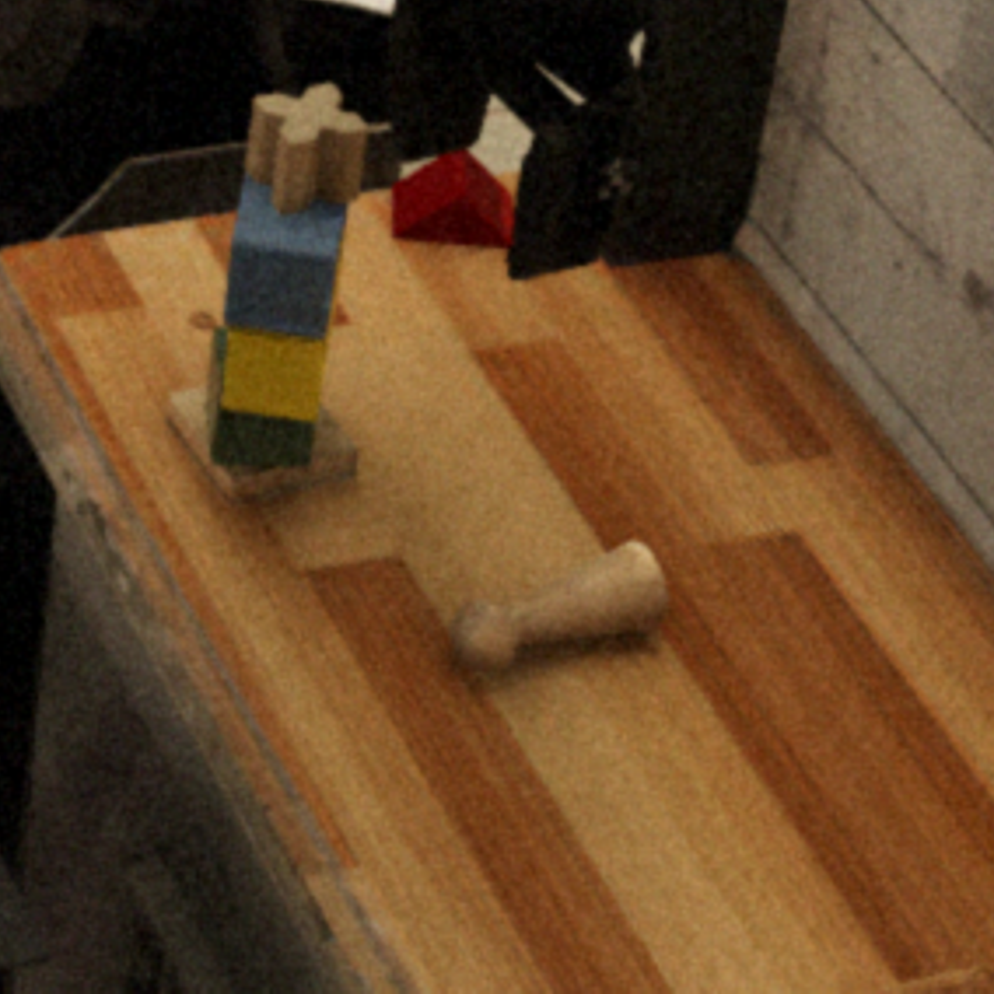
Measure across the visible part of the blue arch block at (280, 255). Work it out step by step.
True size ≈ 2.9 cm
Opposite edges: (231, 247), (335, 265)
Size in pixels = √((335 - 231)² + (265 - 247)²) = 106 px
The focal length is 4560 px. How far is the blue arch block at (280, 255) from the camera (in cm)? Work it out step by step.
Distance = focal length · true size / size in pixels = 4560 · 2.9 / 106 = 124.8 cm
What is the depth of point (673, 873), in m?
1.214
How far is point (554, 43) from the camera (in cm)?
119.3
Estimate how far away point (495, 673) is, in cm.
127.6
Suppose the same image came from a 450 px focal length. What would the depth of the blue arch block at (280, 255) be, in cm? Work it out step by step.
Distance = focal length · true size / size in pixels = 450 · 2.9 / 106 = 12.3 cm
